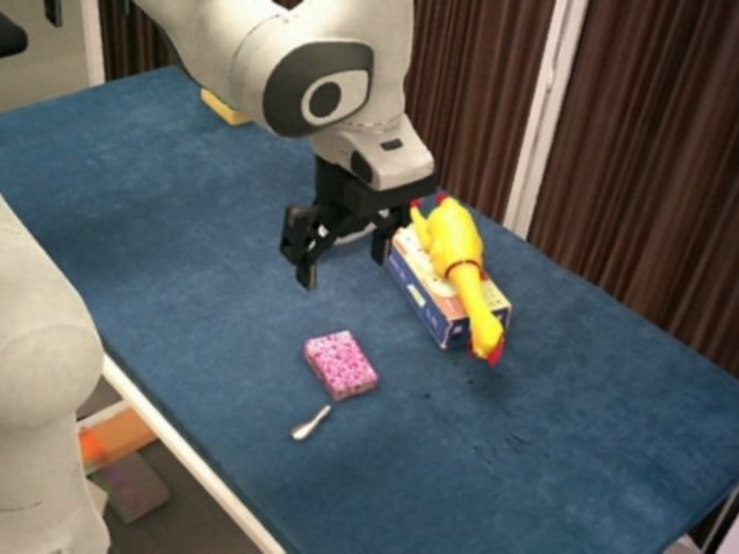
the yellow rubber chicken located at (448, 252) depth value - 1222 mm
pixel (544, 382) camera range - 1181 mm
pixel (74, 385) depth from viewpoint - 634 mm
